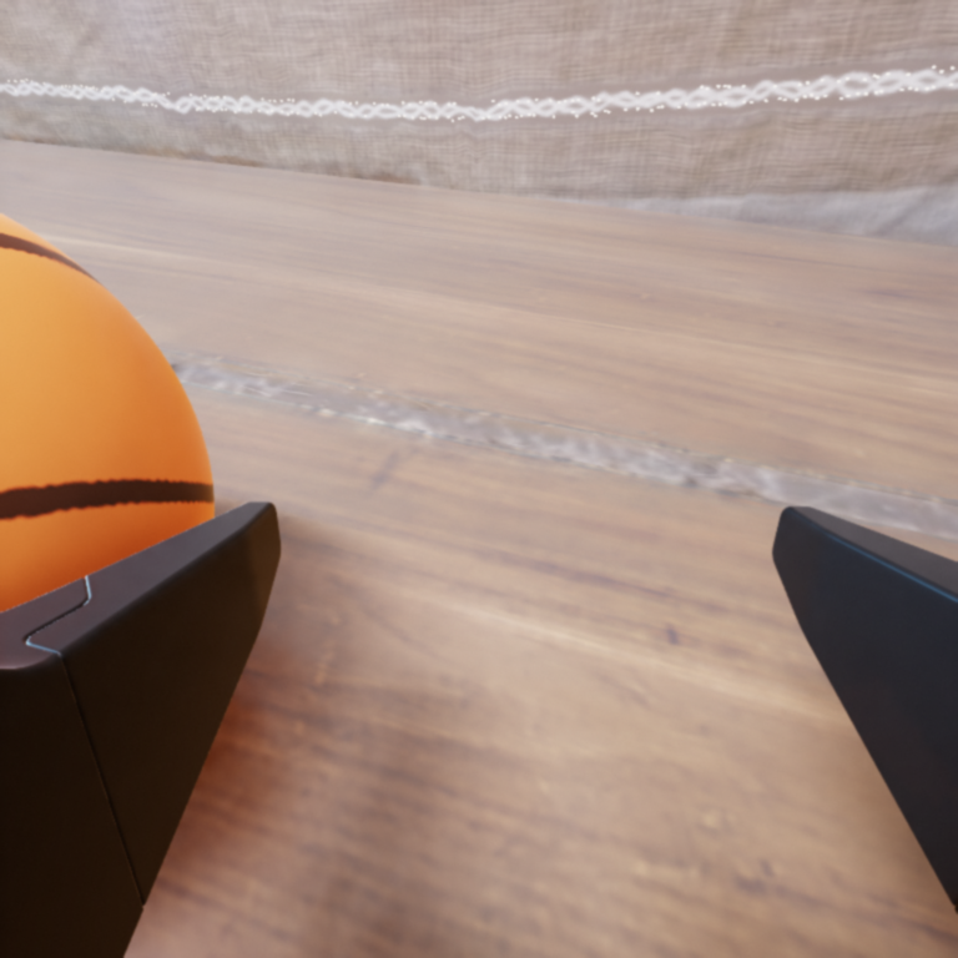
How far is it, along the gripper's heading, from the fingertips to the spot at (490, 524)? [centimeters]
About 7.3 cm.
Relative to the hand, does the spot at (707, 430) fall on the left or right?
Right, as far as I can tell.
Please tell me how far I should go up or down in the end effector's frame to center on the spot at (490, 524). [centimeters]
The gripper's vertical error to the spot at (490, 524), expressed in its own frame, is 3.9 cm down.
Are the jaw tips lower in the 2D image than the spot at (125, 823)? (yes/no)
No.
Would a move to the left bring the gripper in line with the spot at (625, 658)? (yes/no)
no
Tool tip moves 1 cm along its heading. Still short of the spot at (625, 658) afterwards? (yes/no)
yes
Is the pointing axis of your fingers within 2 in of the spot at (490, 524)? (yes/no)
yes
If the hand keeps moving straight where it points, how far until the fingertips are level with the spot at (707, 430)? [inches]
Looks like 4.7 in.
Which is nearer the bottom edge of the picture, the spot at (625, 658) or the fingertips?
The spot at (625, 658) is closer to the bottom edge than the fingertips.
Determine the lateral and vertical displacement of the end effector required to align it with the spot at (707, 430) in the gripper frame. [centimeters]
Move the gripper 7.4 cm right and 2.7 cm down.
